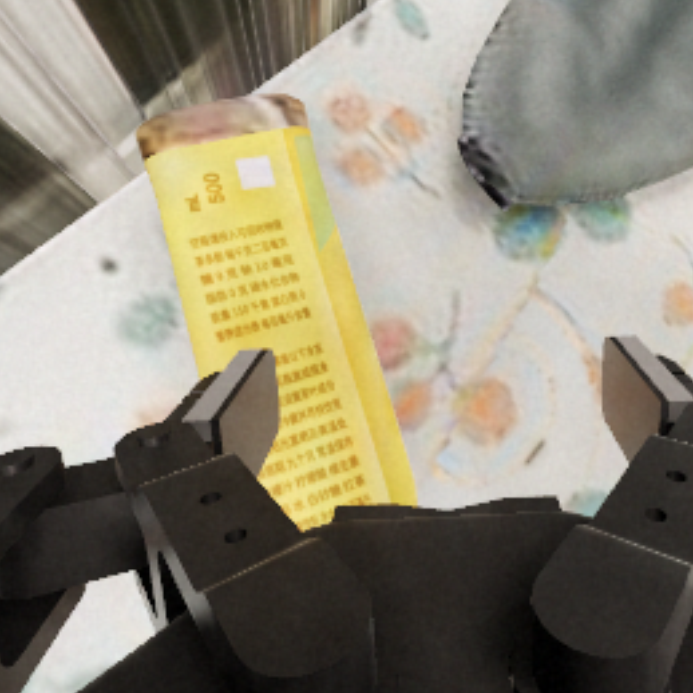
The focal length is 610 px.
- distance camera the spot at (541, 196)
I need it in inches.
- about 9.9in
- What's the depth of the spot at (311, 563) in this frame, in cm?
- about 6.6cm
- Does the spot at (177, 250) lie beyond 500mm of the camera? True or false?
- false
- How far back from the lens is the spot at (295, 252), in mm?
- about 203mm
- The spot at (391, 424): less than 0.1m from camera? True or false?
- false
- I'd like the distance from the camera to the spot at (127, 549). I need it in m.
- about 0.110m
